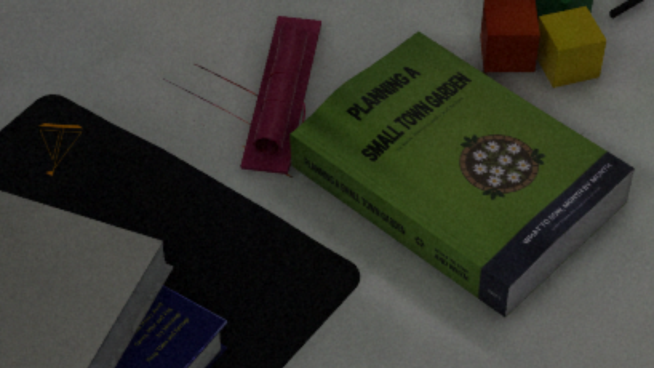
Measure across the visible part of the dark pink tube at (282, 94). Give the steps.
Real span ≈ 4.4 cm
Edge pixels: (259, 89), (303, 100)
Apparent span = √((303 − 259)² + (100 − 89)²) = 45 px
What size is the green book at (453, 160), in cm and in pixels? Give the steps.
Real span ≈ 26.2 cm
Edge pixels: (344, 83), (578, 249)
Apparent span = √((578 − 344)² + (249 − 83)²) = 287 px
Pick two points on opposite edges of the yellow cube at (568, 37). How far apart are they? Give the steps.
Real span ≈ 6.8 cm
Edge pixels: (563, 11), (578, 81)
Apparent span = √((578 − 563)² + (81 − 11)²) = 72 px
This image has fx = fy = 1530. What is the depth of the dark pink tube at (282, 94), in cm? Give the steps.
Distance from the camera = focal length × real span ÷ apparent span = 1530 × 4.4 ÷ 45 = 149.6 cm
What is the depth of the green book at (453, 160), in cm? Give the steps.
Distance from the camera = focal length × real span ÷ apparent span = 1530 × 26.2 ÷ 287 = 139.7 cm
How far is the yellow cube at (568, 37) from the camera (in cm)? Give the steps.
Distance from the camera = focal length × real span ÷ apparent span = 1530 × 6.8 ÷ 72 = 144.5 cm
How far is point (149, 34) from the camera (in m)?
1.501
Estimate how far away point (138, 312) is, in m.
1.247
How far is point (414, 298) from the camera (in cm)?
132.1
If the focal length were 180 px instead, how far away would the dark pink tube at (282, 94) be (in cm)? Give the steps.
Distance from the camera = focal length × real span ÷ apparent span = 180 × 4.4 ÷ 45 = 17.6 cm
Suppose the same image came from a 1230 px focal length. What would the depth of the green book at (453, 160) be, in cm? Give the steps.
Distance from the camera = focal length × real span ÷ apparent span = 1230 × 26.2 ÷ 287 = 112.3 cm
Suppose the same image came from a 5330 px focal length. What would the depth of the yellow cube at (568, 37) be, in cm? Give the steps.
Distance from the camera = focal length × real span ÷ apparent span = 5330 × 6.8 ÷ 72 = 503.4 cm
